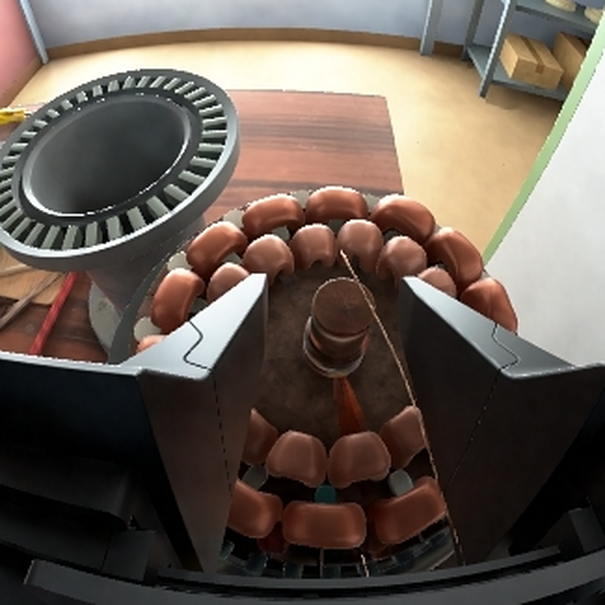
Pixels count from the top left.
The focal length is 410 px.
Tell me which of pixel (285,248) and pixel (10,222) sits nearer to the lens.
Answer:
pixel (285,248)
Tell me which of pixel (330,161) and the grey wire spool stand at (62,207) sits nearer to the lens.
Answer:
the grey wire spool stand at (62,207)
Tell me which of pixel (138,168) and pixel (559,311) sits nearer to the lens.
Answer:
pixel (138,168)
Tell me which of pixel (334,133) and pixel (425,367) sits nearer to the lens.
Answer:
pixel (425,367)
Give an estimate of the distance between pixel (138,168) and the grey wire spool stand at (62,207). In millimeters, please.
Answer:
65 millimetres
